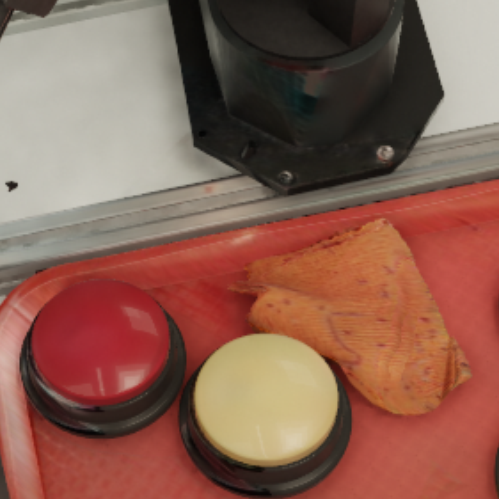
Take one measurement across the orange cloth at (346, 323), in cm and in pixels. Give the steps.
Physical span ≈ 10.3 cm
Endpoints: (307, 247), (393, 413)
Span in the image = √((393 - 307)² + (413 - 247)²) = 187 px
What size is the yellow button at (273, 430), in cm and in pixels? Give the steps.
Physical span ≈ 8.3 cm
Endpoints: (213, 352), (315, 484)
Span in the image = √((315 - 213)² + (484 - 352)²) = 167 px
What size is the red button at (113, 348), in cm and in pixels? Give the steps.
Physical span ≈ 8.4 cm
Endpoints: (44, 418), (159, 303)
Span in the image = √((159 - 44)² + (418 - 303)²) = 163 px
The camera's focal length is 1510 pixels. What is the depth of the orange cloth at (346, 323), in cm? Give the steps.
Depth = focal length · physical span / span in the image = 1510 · 10.3 / 187 = 83.2 cm
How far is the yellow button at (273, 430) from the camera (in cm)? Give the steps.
Depth = focal length · physical span / span in the image = 1510 · 8.3 / 167 = 75.0 cm
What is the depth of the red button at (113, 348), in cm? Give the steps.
Depth = focal length · physical span / span in the image = 1510 · 8.4 / 163 = 77.8 cm
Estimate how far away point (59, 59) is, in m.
0.929
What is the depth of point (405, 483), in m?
0.758
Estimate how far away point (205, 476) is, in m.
0.768
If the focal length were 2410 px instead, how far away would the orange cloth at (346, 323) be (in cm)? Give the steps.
Depth = focal length · physical span / span in the image = 2410 · 10.3 / 187 = 132.7 cm
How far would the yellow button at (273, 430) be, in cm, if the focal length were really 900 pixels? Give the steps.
Depth = focal length · physical span / span in the image = 900 · 8.3 / 167 = 44.7 cm
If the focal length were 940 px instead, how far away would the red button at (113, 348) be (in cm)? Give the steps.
Depth = focal length · physical span / span in the image = 940 · 8.4 / 163 = 48.4 cm
